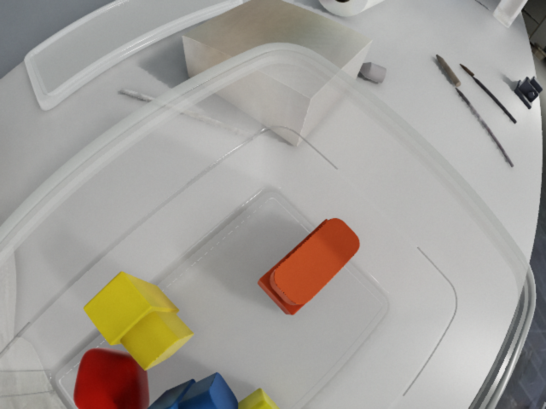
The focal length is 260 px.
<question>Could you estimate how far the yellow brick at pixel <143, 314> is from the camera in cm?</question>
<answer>10.9</answer>
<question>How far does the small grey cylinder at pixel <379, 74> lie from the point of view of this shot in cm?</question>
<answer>27.8</answer>
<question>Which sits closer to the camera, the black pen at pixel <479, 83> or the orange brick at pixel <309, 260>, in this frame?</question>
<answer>orange brick</answer>
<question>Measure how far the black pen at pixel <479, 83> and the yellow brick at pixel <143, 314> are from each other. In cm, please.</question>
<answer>58.3</answer>
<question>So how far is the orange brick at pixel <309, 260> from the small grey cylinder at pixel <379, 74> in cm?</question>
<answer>25.5</answer>
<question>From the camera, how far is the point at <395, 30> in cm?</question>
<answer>37.8</answer>
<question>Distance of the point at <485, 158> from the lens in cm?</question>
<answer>27.7</answer>
